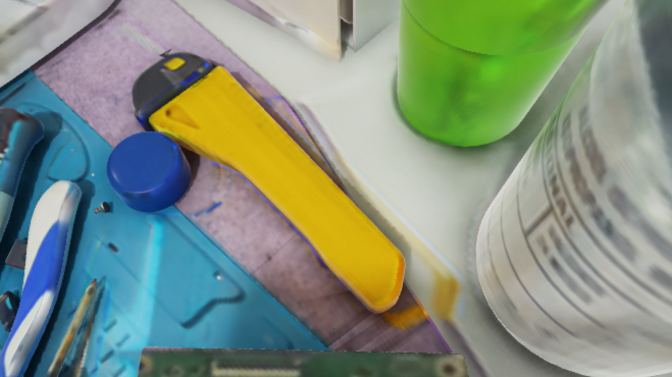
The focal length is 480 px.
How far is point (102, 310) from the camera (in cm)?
18.1
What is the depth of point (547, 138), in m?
0.114
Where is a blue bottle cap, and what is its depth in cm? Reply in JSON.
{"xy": [137, 178], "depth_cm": 18.3}
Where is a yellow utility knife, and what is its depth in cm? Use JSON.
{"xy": [269, 153], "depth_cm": 18.3}
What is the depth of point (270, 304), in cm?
17.5
